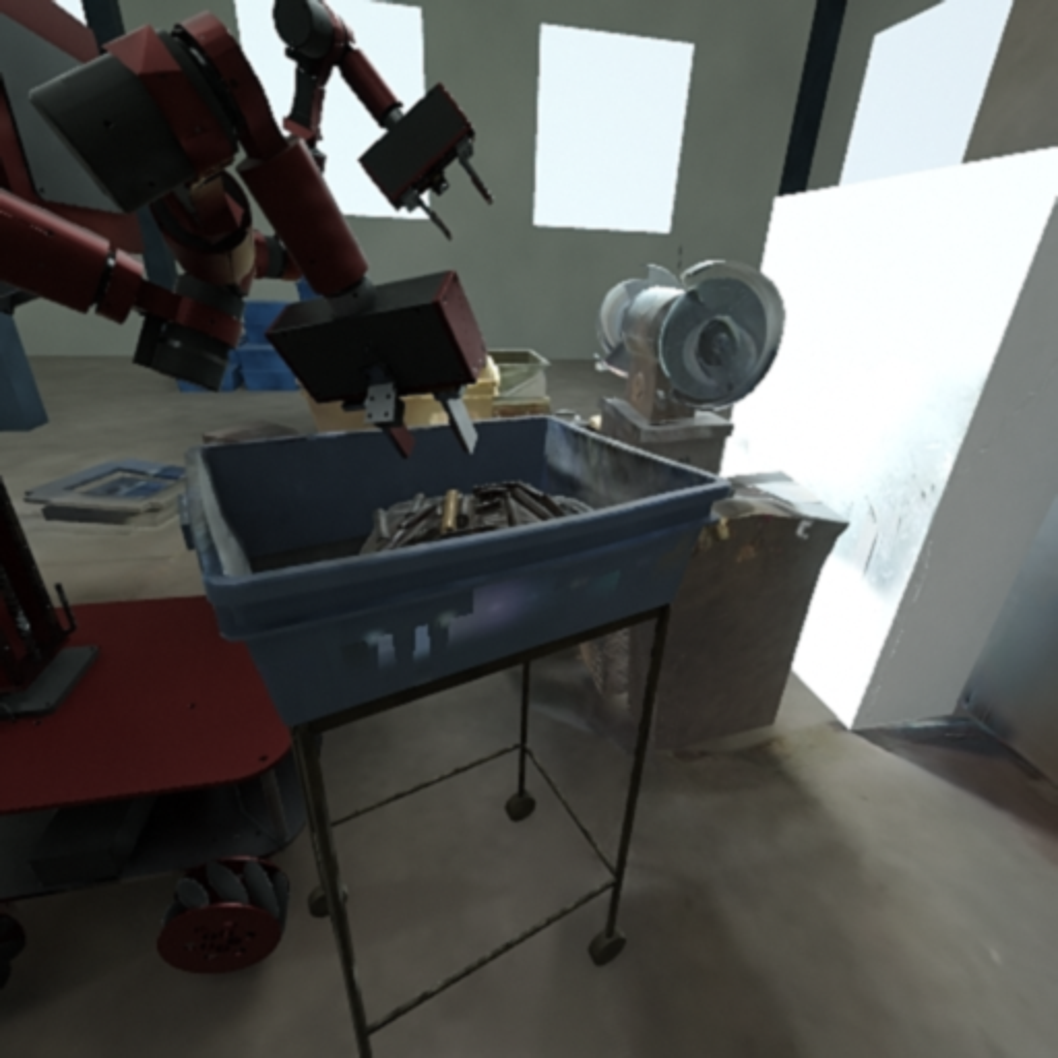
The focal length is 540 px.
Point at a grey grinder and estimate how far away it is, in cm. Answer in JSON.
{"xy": [722, 331], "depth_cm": 104.0}
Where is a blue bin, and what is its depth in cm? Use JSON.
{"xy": [282, 507], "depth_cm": 65.6}
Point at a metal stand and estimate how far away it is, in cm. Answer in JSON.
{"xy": [335, 889], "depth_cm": 51.8}
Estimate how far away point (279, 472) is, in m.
0.642
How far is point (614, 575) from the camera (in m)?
0.528
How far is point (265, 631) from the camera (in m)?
0.357
